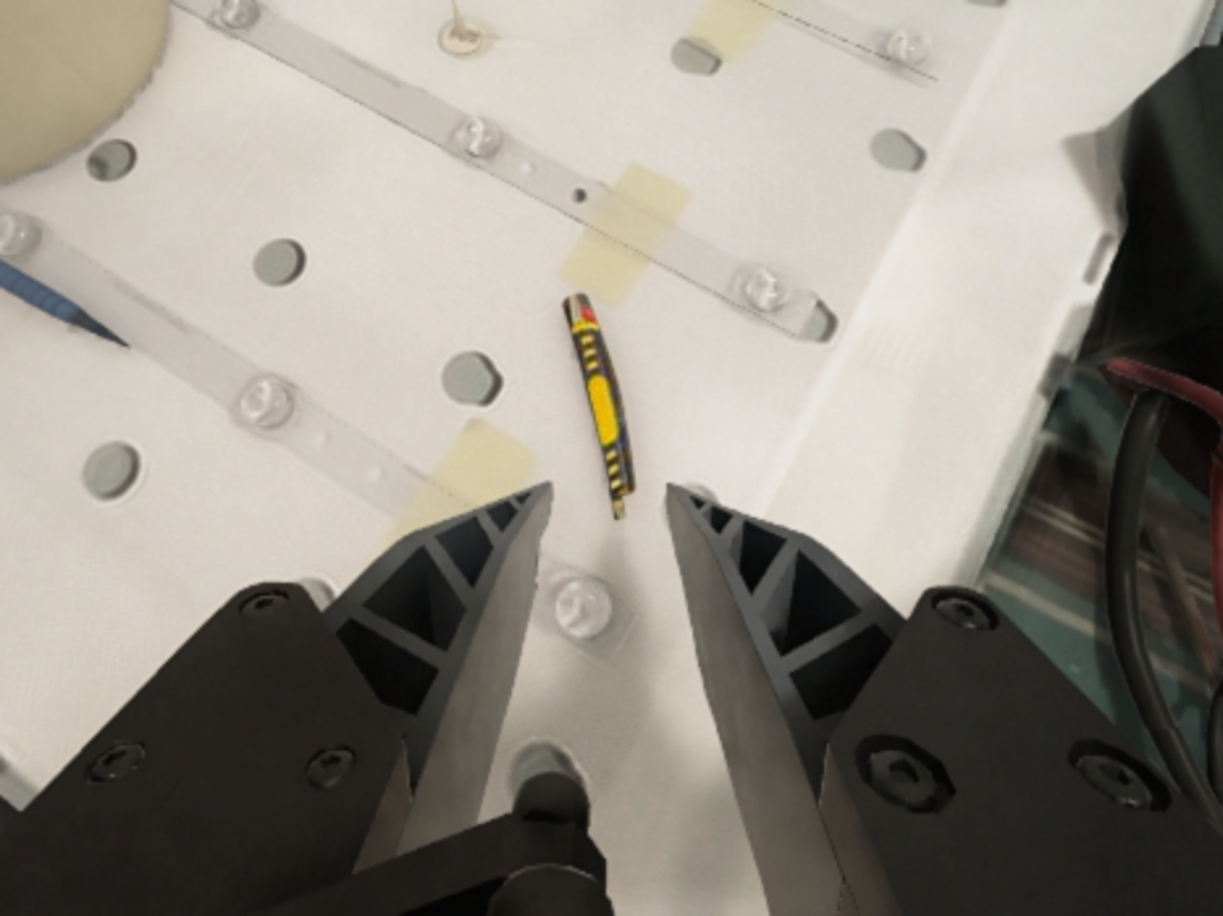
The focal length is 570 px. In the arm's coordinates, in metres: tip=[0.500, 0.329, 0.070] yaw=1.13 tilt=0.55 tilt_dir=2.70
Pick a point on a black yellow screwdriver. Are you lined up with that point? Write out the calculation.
Black yellow screwdriver: pixel (623, 476)
Spot straight below the gripper: (609, 502)
Offset right in the image ≈ 0.004 m
Offset up in the image ≈ 0.008 m
Image right, in the arm's axes = (cos(yaw), sin(yaw)) = (cos(1.13), sin(1.13)) = (0.427, 0.904)
Image up, in the arm's axes = (-sin(yaw), cos(yaw)) = (-0.904, 0.427)
Move = offset right × image right + offset up × image up = 0.004 × (0.427, 0.904) + 0.008 × (-0.904, 0.427) = (-0.006, 0.007) m
New position = tip + move = (0.500, 0.329) + (-0.006, 0.007) = (0.494, 0.336) m
Distance to move = √((-0.006)² + 0.007²) = 0.009 m
Lined up (within 0.02 m)? 0.009 < 0.02, so yes
